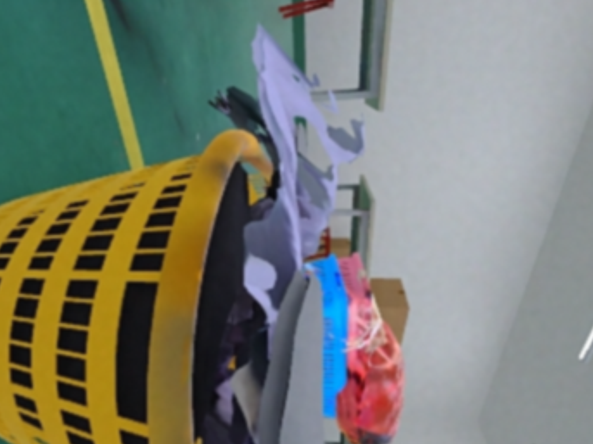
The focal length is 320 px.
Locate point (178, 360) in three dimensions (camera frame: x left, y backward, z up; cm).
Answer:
(6.5, -16.7, -7.6)

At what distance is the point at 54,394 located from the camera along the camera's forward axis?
20.2 centimetres

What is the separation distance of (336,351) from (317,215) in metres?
0.738

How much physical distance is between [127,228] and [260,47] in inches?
6.10

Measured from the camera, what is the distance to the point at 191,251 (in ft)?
0.630

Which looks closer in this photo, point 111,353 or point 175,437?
point 175,437

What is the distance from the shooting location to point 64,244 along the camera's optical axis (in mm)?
245

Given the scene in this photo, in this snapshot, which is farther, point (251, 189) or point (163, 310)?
point (251, 189)

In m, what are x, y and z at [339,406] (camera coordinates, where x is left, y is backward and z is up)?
(-0.138, -0.979, -0.587)

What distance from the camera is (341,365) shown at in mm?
946

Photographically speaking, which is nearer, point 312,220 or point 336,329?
point 312,220

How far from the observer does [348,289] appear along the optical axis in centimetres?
96.8

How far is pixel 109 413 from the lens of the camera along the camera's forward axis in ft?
0.616

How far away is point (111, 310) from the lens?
202 mm

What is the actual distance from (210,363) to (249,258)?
0.146 metres

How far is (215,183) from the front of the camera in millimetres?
231

